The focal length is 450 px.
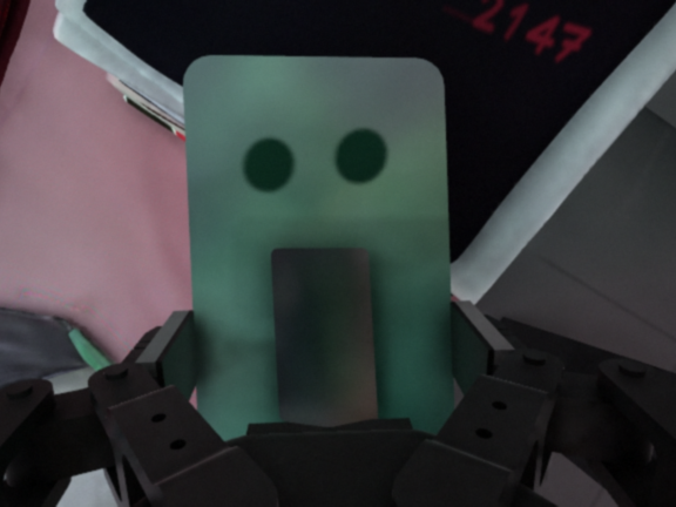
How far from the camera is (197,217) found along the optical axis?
139 millimetres

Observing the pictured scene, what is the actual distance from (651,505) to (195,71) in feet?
0.505

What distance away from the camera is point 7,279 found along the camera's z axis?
33.2cm

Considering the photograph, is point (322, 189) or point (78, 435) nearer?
point (78, 435)

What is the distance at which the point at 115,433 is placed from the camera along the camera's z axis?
78 mm

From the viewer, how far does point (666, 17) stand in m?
0.218

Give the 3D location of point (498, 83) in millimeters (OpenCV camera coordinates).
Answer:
(72, -77, 208)

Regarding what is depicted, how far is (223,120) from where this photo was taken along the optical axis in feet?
0.455

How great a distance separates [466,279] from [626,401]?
0.143m

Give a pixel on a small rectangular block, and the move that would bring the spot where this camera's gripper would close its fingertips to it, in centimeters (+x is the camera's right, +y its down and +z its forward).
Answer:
(313, 292), offset (-0.2, -1.3, -1.6)

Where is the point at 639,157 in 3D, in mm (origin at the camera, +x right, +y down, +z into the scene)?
(598, -190, 925)

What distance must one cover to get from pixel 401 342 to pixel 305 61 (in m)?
0.093

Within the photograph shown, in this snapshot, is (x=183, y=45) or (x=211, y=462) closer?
(x=211, y=462)

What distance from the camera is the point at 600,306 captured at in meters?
0.919

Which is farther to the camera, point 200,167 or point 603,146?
point 603,146

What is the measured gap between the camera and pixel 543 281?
0.914 metres

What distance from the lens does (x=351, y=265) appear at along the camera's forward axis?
136mm

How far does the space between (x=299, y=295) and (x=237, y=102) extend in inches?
2.48
